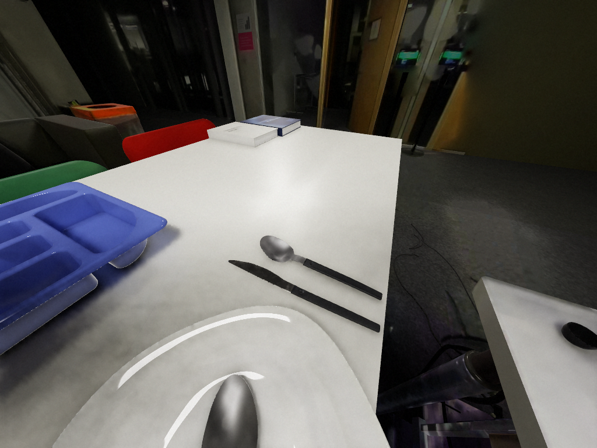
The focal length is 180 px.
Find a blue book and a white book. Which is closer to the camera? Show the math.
Blue book: at (276, 121), depth ≈ 87.1 cm
White book: at (248, 135), depth ≈ 68.4 cm
Comparison: 68.4 < 87.1
Closer: white book
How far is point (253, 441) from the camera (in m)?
0.133
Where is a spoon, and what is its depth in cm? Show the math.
Pixel: (228, 416)
Edges: (209, 411), (256, 411)
Apparent size = 256 - 209 = 47 px
Physical size ≈ 3.8 cm
Depth = focal length × physical size / apparent size = 180 × 3.8 / 47 = 14.6 cm
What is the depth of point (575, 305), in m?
0.209
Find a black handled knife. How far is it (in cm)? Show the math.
Pixel: (297, 292)
Edges: (235, 260), (380, 331)
Apparent size = √((380 - 235)² + (331 - 260)²) = 161 px
Physical size ≈ 20.9 cm
Depth = focal length × physical size / apparent size = 180 × 20.9 / 161 = 23.4 cm
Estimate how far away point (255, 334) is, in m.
0.172
